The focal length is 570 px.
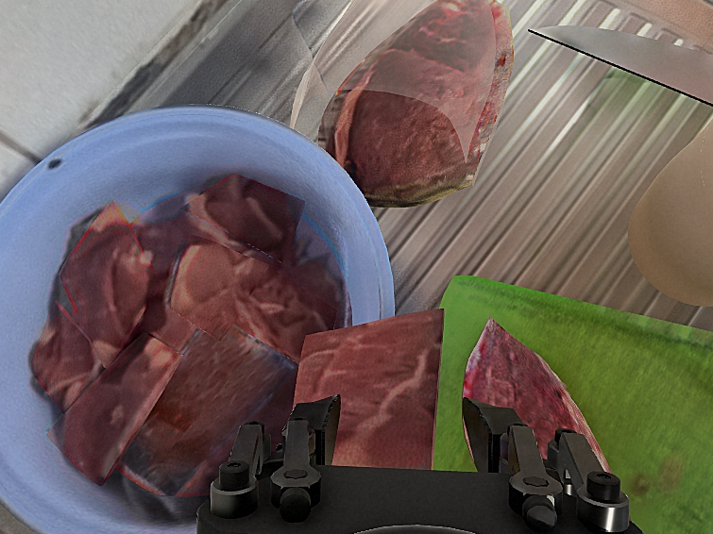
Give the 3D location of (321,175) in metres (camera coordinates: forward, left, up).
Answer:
(0.315, 0.019, 0.051)

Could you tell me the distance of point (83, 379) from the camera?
0.35 meters

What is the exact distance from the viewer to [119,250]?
0.35m

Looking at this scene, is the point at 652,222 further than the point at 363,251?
Yes

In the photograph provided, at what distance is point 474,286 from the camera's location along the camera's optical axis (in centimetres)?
36.9

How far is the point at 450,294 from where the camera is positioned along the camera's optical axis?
36.9 centimetres

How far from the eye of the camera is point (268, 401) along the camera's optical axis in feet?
1.13

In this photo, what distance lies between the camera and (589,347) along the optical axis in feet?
1.16

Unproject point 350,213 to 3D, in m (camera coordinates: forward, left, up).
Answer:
(0.308, 0.003, 0.029)

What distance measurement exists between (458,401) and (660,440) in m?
0.12

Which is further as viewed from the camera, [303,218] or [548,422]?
[303,218]

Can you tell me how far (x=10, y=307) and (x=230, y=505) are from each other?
0.30m

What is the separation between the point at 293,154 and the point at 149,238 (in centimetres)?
12.5

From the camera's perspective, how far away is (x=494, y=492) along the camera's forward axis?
131 mm

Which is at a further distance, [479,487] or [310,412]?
[310,412]

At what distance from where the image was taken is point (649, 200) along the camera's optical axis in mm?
339

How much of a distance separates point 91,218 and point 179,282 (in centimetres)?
9.2
